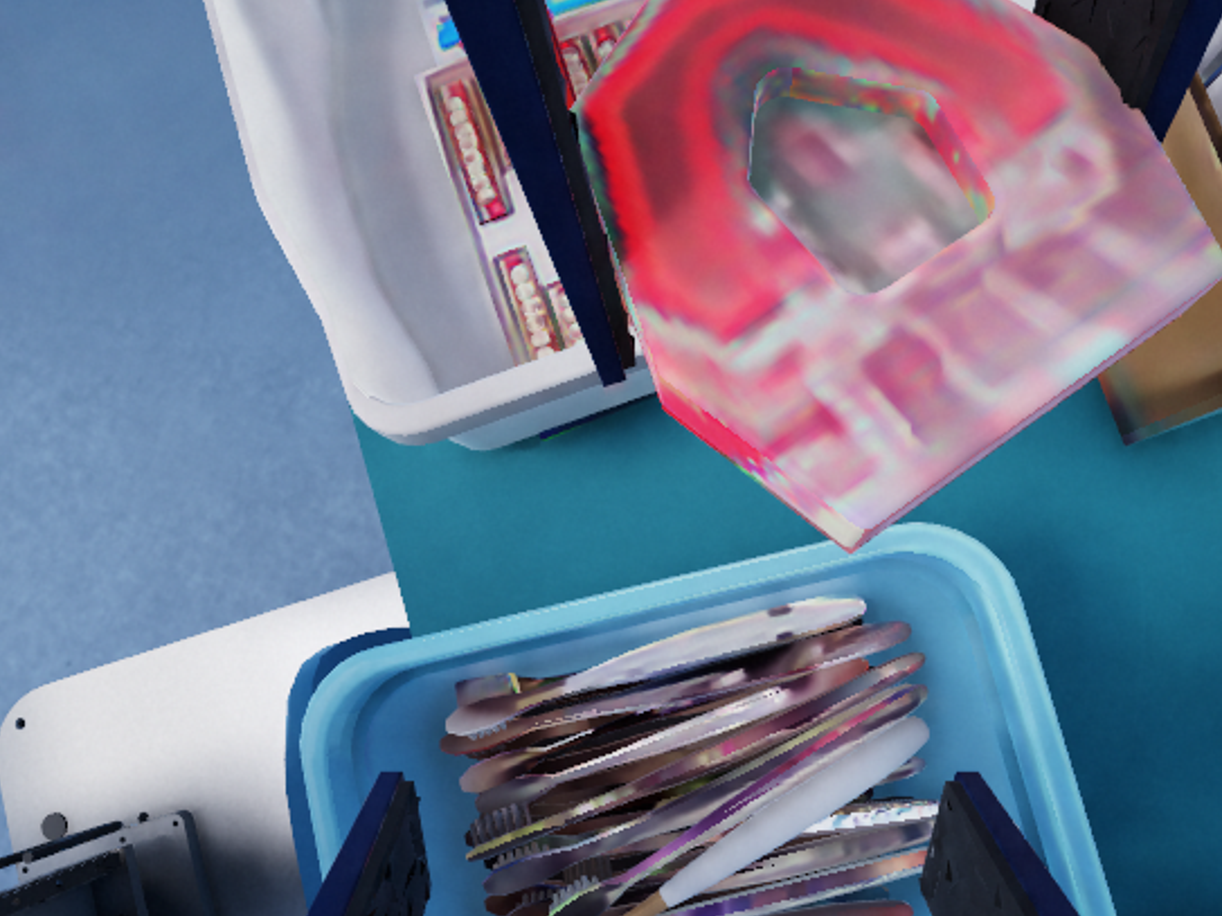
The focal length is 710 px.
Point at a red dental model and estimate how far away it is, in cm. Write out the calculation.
Location: (806, 275)
Opposite edges: (641, 349), (1073, 36)
Span in the image = √((1073 − 641)² + (349 − 36)²) = 533 px
Physical span ≈ 7.2 cm
Distance = focal length × physical span ÷ span in the image = 710 × 7.2 ÷ 533 = 9.6 cm
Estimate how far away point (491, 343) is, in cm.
35.7
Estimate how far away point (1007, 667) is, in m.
0.214
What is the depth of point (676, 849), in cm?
25.4
